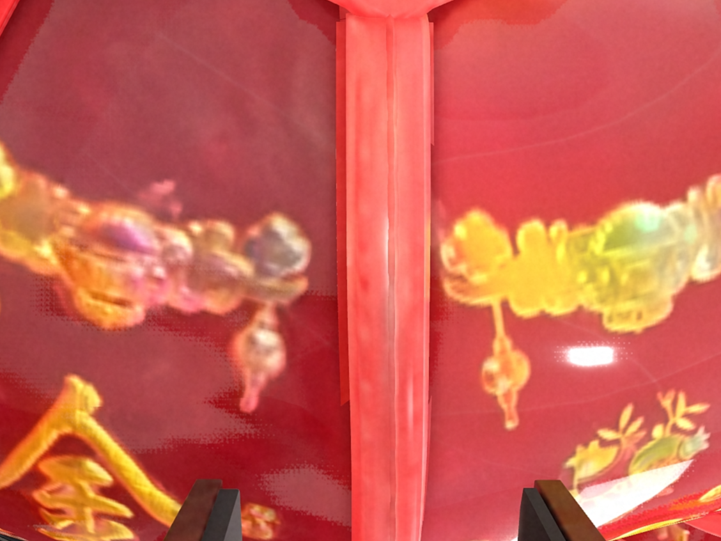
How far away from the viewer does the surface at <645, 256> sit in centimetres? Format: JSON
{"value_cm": 11.4}
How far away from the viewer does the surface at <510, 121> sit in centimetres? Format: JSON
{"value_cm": 11.1}
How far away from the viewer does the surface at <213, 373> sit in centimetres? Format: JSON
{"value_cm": 11.6}
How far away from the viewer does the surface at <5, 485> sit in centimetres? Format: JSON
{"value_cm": 14.0}
